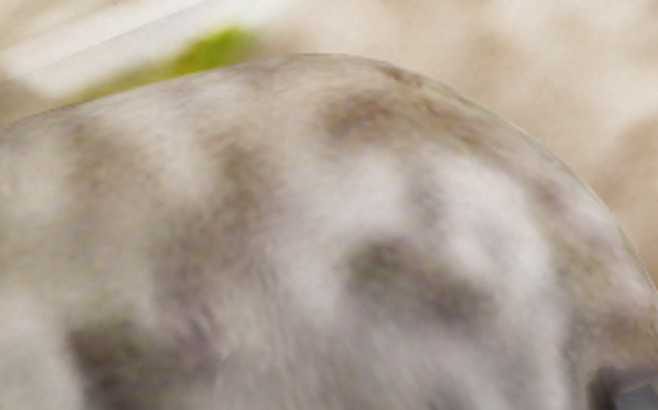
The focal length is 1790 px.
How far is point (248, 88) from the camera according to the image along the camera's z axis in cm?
10.4

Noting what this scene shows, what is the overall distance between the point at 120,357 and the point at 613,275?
1.16 inches

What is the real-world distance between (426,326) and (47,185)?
2.3 centimetres

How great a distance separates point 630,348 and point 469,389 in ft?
0.049

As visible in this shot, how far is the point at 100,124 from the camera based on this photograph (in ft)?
0.339

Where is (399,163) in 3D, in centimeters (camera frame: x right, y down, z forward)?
(0.4, -0.2, 10.0)

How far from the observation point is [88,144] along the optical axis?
10.2 centimetres

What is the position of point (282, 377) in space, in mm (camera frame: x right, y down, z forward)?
(-2, 8, 88)

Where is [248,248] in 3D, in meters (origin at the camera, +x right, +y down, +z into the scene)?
(-0.004, 0.002, 0.096)

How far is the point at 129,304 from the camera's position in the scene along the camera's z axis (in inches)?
3.64

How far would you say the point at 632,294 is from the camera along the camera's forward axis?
10.3 centimetres

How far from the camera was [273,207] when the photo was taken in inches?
3.84

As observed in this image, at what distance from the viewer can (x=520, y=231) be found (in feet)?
0.326

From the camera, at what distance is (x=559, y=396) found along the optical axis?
0.098 metres

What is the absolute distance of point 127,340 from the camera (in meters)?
0.091

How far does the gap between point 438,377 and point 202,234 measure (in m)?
0.015
